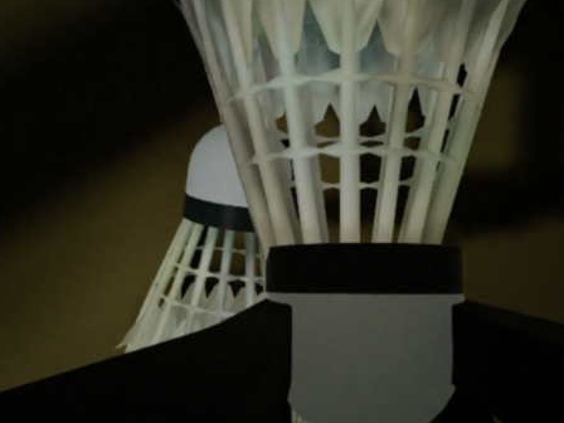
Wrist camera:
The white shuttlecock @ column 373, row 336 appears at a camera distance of 8 cm.
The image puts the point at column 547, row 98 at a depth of 17 cm.
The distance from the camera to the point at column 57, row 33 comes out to 18 cm.
